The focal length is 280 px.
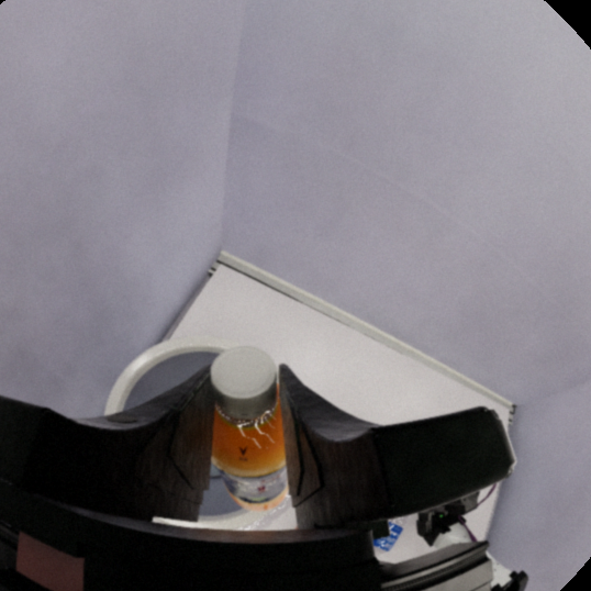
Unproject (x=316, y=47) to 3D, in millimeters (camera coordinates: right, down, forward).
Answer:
(39, -359, 293)

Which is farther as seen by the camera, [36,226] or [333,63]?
[333,63]

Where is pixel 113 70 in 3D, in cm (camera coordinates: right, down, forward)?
(-16.9, -22.1, 16.6)

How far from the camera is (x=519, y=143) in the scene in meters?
0.28

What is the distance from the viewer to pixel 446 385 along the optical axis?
73.5 centimetres

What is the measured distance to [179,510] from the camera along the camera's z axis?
0.07 m

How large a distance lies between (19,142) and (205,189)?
397 millimetres

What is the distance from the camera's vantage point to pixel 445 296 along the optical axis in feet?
1.88

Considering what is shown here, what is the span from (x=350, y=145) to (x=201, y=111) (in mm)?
243

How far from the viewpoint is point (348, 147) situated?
0.41 m

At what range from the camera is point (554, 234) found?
0.34 metres

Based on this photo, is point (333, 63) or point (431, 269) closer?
point (333, 63)

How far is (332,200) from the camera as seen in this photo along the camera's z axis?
512mm

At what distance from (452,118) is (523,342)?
57.7 cm

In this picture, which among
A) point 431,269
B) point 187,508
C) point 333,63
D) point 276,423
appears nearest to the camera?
point 187,508

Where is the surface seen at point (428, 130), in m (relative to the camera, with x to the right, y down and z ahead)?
(0.203, -0.246, 0.335)

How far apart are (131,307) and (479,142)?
24.69 inches

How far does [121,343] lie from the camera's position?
0.44m

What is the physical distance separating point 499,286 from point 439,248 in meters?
0.16

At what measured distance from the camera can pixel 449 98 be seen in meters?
0.28

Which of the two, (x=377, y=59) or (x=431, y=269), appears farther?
(x=431, y=269)

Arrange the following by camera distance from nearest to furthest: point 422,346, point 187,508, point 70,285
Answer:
point 187,508 < point 70,285 < point 422,346

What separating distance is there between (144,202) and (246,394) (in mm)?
349
